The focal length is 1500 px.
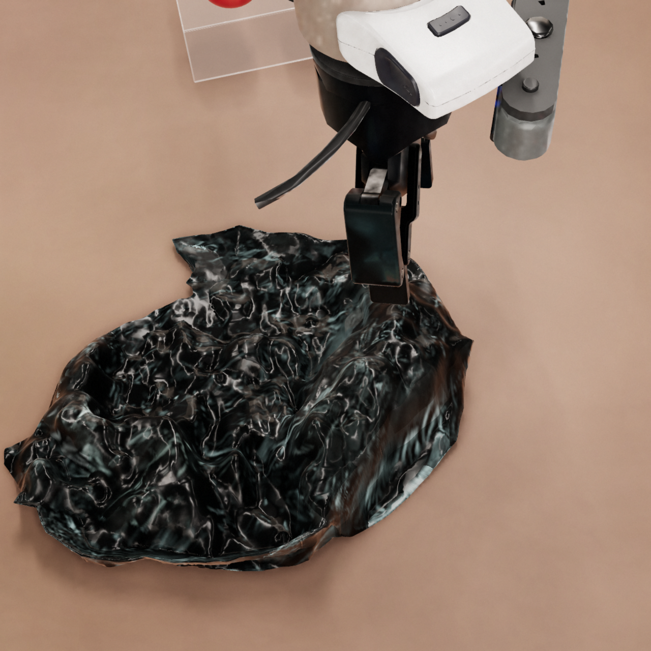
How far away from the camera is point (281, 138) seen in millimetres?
1562

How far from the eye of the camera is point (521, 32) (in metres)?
0.713

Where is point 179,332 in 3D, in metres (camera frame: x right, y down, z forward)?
(-0.137, 0.007, 1.416)

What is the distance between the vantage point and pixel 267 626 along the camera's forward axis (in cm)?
126.2

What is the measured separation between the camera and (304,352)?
1.400m

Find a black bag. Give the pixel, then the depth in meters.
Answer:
(265, 455), 1.339 meters

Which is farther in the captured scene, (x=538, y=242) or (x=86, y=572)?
(x=538, y=242)

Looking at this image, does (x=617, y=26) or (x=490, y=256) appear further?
(x=617, y=26)

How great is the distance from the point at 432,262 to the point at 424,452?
0.703 ft

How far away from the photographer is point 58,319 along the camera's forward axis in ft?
4.773

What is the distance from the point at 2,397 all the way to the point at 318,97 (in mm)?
463

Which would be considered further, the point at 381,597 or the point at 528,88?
the point at 381,597

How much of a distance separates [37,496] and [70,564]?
0.218ft

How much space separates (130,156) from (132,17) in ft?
0.666

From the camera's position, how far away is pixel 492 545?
128.7 centimetres

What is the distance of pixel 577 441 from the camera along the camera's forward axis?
1.337 m

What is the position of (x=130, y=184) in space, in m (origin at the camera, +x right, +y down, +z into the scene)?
(-0.200, -0.144, 1.542)

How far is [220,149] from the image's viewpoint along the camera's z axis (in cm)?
155.9
